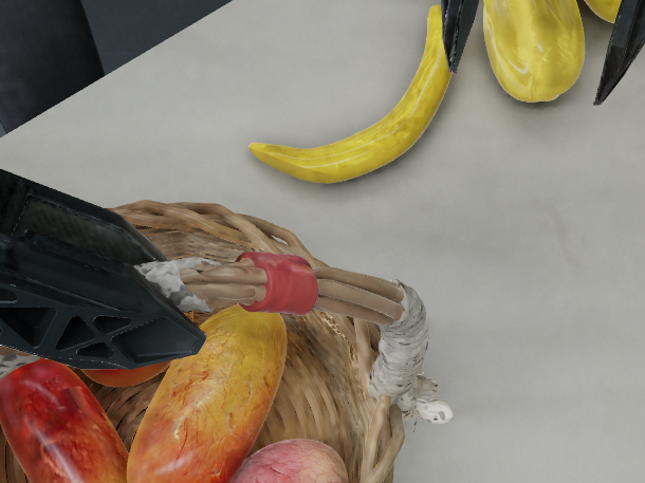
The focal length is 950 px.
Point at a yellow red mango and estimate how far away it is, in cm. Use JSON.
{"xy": [216, 431], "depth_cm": 42.0}
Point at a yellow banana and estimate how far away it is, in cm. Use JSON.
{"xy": [387, 146], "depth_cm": 55.2}
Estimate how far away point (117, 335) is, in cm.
23.1
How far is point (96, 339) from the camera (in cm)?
22.2
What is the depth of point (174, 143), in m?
0.575
